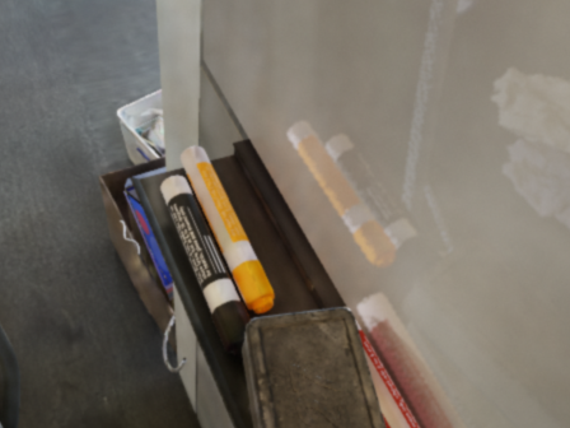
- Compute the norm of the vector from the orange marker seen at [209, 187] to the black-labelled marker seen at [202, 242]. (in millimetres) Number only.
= 40
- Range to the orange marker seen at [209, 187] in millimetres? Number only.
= 333
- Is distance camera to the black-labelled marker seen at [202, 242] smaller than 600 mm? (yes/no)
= Yes
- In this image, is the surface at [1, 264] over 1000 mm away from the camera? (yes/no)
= Yes
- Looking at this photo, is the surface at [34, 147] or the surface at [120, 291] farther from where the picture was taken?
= surface at [34, 147]
